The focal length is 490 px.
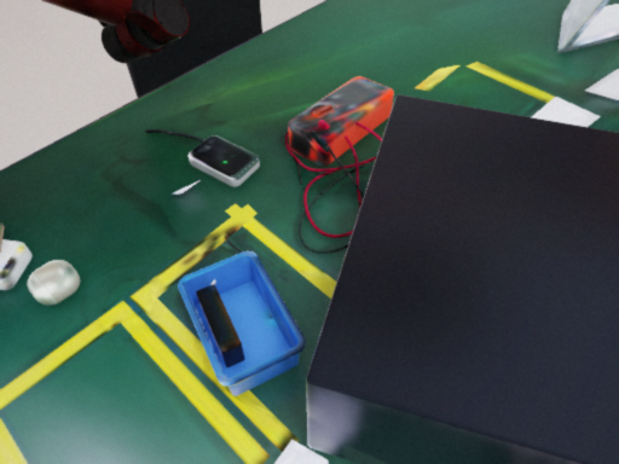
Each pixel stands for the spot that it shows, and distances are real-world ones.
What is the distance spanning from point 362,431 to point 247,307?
0.789 feet

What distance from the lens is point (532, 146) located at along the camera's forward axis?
1.747ft

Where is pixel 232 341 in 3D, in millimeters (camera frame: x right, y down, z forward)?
(-84, 119, 534)

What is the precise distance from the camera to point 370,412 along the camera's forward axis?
37.9 cm

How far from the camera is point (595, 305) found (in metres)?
0.409

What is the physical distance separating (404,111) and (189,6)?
93.9 centimetres

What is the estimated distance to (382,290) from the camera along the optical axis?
0.418 meters

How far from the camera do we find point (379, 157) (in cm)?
52.3

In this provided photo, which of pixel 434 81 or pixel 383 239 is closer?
pixel 383 239

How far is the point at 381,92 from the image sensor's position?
2.676 ft

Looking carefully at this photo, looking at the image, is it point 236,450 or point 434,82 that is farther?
point 434,82

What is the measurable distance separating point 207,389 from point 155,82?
1.023 meters

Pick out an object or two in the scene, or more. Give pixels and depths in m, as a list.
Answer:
- white earbud case (59,285): 0.601 m
- small rounded rectangular block (212,156): 0.761 m
- orange multimeter (328,117): 0.767 m

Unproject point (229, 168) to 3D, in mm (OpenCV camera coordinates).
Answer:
(-122, -96, 744)

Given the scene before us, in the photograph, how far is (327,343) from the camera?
1.271ft

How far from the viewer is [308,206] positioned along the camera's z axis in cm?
71.5

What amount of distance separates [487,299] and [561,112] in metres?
0.587

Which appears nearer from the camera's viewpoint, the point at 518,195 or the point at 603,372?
the point at 603,372
